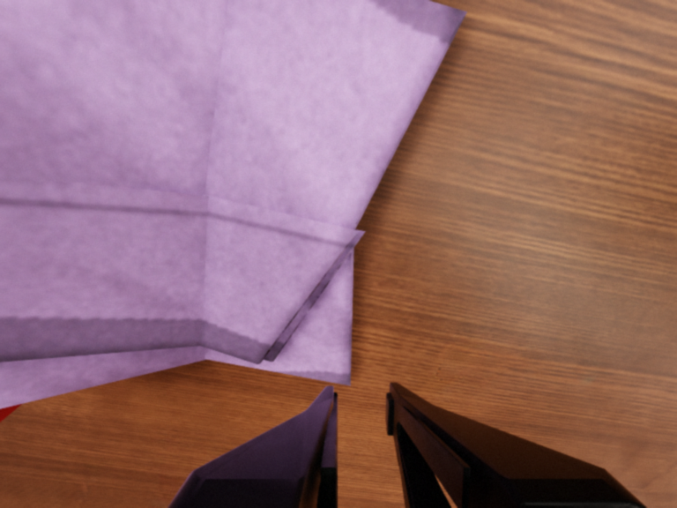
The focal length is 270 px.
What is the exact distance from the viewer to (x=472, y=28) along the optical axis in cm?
9.0

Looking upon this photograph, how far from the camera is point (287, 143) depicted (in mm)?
92

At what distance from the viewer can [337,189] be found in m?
0.097

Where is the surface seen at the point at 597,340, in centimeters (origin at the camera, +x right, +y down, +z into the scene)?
(13.8, 4.6, 14.2)

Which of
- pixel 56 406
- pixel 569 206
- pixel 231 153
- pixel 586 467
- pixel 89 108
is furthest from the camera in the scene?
pixel 56 406

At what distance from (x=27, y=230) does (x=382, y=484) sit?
24.0 centimetres

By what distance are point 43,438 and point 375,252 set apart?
0.797 ft

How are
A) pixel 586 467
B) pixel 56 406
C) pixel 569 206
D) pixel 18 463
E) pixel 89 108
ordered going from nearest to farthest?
pixel 586 467 < pixel 89 108 < pixel 569 206 < pixel 56 406 < pixel 18 463

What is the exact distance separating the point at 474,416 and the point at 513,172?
0.146m

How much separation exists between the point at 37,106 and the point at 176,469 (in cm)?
22.3

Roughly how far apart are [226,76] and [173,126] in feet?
0.077

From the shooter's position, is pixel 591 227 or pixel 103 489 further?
pixel 103 489

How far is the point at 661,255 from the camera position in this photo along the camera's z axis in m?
0.123

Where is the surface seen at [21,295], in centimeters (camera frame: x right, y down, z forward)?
(-9.3, 1.2, 7.8)

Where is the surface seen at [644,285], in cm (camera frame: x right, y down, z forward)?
(14.8, 1.5, 12.9)

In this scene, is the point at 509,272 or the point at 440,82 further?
the point at 509,272

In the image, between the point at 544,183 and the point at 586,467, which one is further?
the point at 544,183

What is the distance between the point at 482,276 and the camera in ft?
0.416

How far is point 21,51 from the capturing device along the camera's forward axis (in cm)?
6.2

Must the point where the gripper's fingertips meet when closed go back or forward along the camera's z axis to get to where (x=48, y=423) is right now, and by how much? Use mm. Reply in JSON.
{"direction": "forward", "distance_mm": 53}

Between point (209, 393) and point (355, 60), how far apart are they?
0.180m

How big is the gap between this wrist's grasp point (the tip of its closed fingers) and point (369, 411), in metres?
0.062

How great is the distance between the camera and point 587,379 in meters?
0.153

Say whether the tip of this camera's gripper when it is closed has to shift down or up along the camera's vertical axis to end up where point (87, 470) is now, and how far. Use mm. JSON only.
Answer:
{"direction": "down", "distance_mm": 90}

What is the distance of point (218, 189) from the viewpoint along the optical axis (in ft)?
0.316

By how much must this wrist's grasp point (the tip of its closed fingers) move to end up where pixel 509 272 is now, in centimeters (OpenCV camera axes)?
(7.2, -5.1, 1.4)

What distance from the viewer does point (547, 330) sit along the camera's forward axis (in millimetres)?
139
